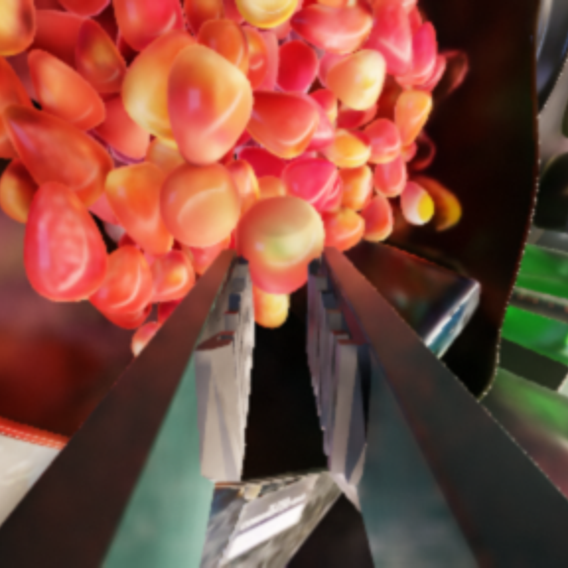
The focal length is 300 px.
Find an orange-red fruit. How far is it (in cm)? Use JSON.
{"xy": [48, 144], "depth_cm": 7.8}
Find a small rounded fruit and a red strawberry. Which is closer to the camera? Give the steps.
Small rounded fruit: pixel (363, 186), depth: about 15.8 cm
Red strawberry: pixel (184, 194), depth: about 8.5 cm
Compare the depths: 8.5 < 15.8
Closer to the camera: red strawberry
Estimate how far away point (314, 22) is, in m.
0.124
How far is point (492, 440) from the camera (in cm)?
2.3
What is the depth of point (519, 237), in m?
0.165
